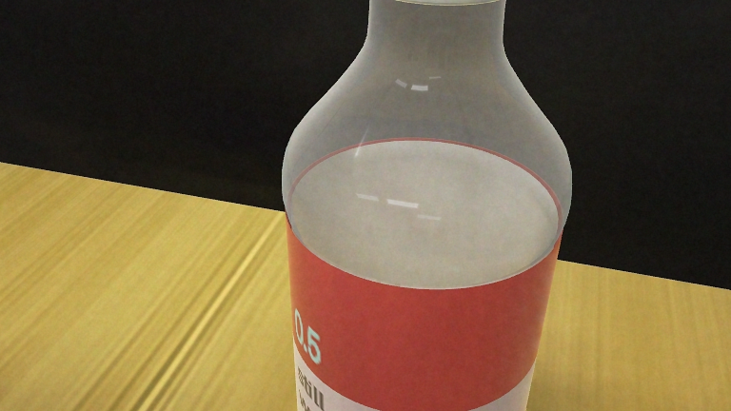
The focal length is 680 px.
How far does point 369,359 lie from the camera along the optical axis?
0.464 feet

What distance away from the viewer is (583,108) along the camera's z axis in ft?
1.28

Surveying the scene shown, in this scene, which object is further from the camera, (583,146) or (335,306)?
(583,146)

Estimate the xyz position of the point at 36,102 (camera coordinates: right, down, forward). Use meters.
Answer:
(-0.252, -0.079, 0.522)

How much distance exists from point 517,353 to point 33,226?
0.31m

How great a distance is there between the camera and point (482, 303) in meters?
0.13

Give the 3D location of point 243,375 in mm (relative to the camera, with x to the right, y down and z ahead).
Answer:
(-51, 71, 286)

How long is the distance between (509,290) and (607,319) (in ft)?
0.68

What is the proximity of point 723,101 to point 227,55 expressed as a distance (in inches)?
11.67

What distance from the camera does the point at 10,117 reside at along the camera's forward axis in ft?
1.77

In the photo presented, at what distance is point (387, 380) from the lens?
143 millimetres

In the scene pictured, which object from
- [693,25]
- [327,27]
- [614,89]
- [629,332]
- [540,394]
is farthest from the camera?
[327,27]

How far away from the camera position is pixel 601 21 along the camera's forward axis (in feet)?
1.19

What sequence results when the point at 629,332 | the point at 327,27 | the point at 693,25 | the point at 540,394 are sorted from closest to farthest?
the point at 540,394
the point at 629,332
the point at 693,25
the point at 327,27

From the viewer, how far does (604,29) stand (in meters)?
0.37

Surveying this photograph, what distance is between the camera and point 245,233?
1.221 feet

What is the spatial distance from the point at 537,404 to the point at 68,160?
0.42 m

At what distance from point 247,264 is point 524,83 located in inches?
7.40

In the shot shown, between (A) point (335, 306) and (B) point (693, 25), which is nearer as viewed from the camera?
(A) point (335, 306)

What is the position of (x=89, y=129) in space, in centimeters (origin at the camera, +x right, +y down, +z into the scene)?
(-21.0, -5.8, 51.8)

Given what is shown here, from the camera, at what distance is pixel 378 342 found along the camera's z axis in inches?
5.44

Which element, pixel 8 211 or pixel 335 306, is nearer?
pixel 335 306

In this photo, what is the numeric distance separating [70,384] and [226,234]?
0.12 m
